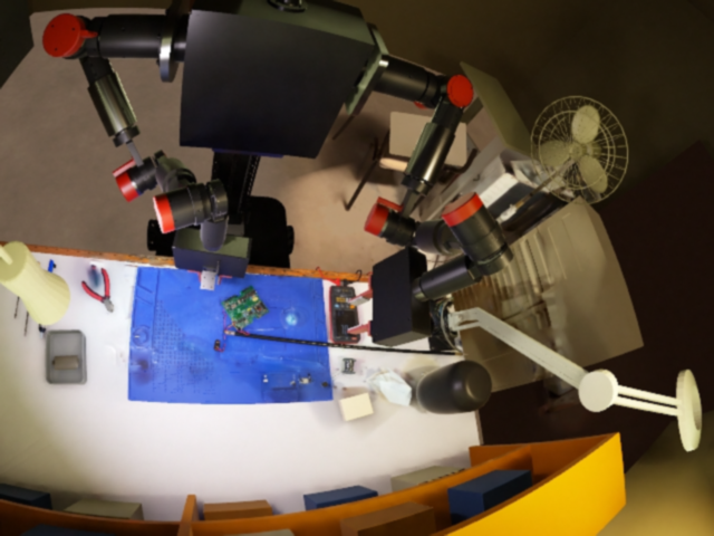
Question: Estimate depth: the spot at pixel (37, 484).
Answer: 14.9 inches

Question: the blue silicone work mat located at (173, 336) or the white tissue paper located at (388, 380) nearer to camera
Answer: The blue silicone work mat

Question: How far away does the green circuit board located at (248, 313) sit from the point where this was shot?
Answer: 28.9 inches

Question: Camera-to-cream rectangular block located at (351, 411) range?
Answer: 28.5 inches

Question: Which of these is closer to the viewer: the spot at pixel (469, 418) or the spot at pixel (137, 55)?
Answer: The spot at pixel (137, 55)

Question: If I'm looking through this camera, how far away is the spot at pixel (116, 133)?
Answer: 20.2 inches

